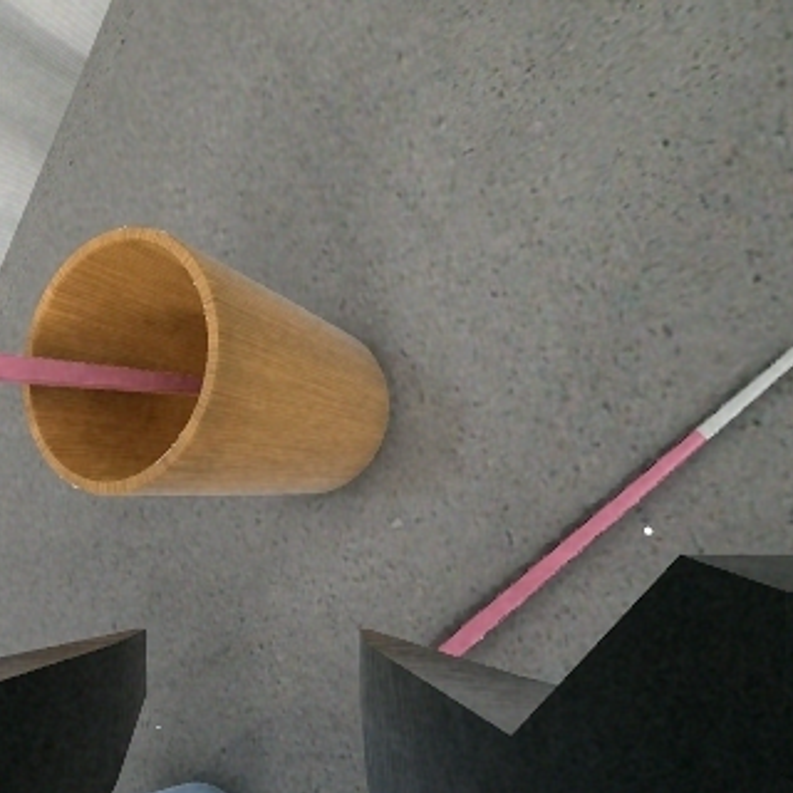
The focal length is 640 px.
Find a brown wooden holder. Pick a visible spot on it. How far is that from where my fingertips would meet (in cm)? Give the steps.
Where the fingertips would meet: at (253, 673), depth ≈ 9.8 cm
Brown wooden holder: at (333, 410), depth ≈ 23.8 cm
Forward = object depth − fingertip depth = 23.8 − 9.8 = 14.0 cm
Right of the fingertips ≈ 1.6 cm
Down from the fingertips ≈ -4.8 cm
Total distance = √(forward² + right² + down²) = √(14.0² + 1.6² + (-4.8)²) = 14.9 cm
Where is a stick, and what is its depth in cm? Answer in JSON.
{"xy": [657, 469], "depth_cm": 23.0}
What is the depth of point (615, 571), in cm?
24.0
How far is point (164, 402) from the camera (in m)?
0.27
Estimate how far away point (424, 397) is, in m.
0.28
